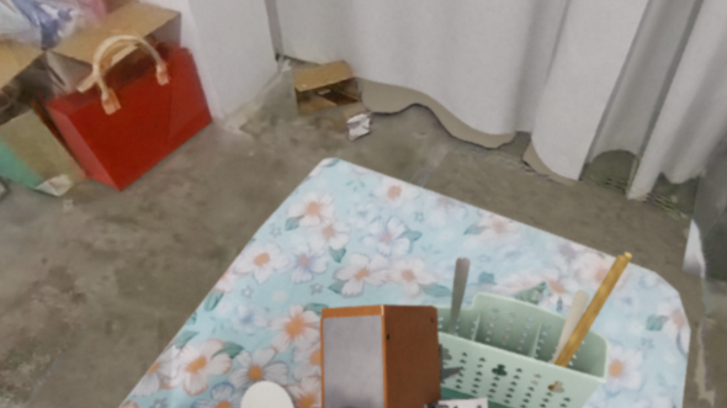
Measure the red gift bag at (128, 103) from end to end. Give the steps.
Physical span ≈ 40.7 cm
Opposite edges: (70, 149), (192, 54)
Span in the image = sqrt((192 - 70)^2 + (149 - 54)^2) = 155 px
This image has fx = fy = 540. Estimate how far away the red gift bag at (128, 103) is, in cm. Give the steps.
Depth = focal length * physical span / span in the image = 540 * 40.7 / 155 = 141.8 cm
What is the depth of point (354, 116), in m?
1.682
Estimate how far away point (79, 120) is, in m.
1.308
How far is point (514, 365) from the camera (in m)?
0.541
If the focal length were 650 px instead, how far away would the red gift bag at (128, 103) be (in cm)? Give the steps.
Depth = focal length * physical span / span in the image = 650 * 40.7 / 155 = 170.7 cm
